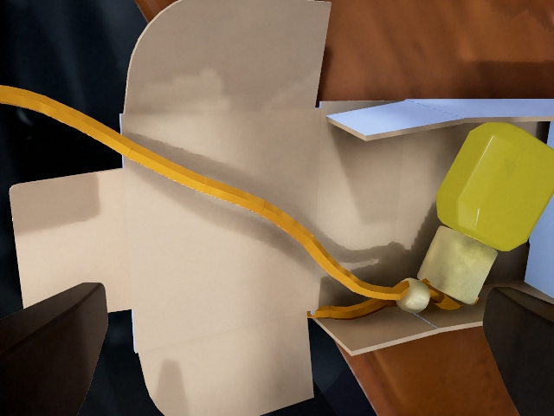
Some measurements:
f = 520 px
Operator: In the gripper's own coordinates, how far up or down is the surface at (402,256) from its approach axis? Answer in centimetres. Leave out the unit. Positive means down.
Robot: 2.1
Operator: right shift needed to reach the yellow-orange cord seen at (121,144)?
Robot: No
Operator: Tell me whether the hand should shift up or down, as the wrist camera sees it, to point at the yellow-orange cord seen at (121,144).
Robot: up
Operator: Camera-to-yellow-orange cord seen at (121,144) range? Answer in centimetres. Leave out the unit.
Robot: 12.8
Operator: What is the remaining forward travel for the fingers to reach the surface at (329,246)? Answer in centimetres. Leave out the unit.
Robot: 6.3
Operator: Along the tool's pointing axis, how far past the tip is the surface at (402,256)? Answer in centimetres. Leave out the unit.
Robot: 7.3
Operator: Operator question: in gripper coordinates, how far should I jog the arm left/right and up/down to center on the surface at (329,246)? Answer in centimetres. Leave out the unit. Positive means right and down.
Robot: 1.4, 1.3
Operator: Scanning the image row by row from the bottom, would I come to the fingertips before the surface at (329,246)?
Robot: Yes
